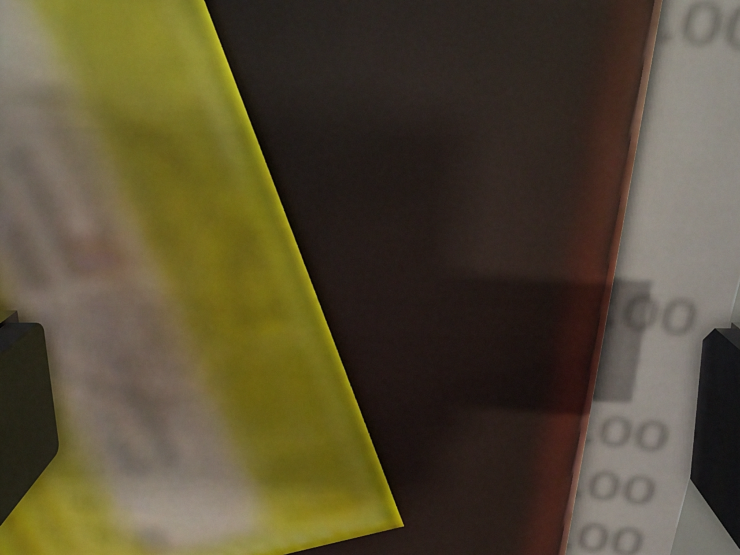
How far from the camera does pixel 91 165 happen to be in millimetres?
78

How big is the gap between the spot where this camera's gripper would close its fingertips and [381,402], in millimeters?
14

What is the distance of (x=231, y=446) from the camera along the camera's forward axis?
0.088 metres

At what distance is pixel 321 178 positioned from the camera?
7.8 centimetres

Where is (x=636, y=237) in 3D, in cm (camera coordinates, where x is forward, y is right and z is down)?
(8.1, 2.9, -0.4)

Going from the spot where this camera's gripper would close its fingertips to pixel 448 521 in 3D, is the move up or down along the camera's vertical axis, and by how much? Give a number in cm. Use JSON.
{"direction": "down", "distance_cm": 1.9}

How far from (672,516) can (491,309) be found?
3.7 centimetres

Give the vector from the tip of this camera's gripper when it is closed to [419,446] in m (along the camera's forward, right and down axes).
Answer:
(0.015, 0.006, 0.009)

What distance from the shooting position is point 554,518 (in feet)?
0.296

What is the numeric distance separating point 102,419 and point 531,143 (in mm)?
58

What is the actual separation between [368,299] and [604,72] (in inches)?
1.32

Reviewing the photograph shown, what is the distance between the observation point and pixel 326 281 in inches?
3.22

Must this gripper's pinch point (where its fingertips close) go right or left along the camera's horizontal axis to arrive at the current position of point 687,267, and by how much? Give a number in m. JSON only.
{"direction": "right", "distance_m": 0.035}

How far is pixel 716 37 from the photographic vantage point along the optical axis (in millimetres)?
74

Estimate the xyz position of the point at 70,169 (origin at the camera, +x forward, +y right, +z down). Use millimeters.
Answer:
(78, -31, -11)

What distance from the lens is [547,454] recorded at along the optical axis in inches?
3.44

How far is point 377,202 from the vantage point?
0.078 meters

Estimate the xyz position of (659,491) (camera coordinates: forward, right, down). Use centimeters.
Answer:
(9.1, 3.6, 2.6)

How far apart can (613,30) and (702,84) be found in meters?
0.012

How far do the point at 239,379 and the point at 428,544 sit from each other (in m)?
0.032

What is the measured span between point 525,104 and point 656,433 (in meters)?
0.043

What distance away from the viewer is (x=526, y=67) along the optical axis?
7.3cm
